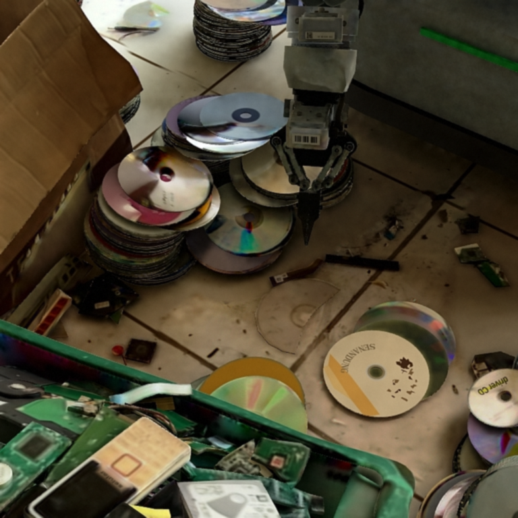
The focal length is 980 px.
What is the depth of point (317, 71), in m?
0.99
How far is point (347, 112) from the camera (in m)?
1.03
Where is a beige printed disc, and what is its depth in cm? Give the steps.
Location: (363, 388)
Opposite edges: (323, 373), (428, 373)
Apparent size = 428 - 323 = 105 px
True size ≈ 12.0 cm
Depth = focal length * true size / apparent size = 980 * 12.0 / 105 = 112.0 cm
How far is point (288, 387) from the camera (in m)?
1.03
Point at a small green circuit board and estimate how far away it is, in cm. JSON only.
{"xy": [468, 257], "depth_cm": 123.0}
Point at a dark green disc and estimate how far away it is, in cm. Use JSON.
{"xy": [402, 328], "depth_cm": 115.5}
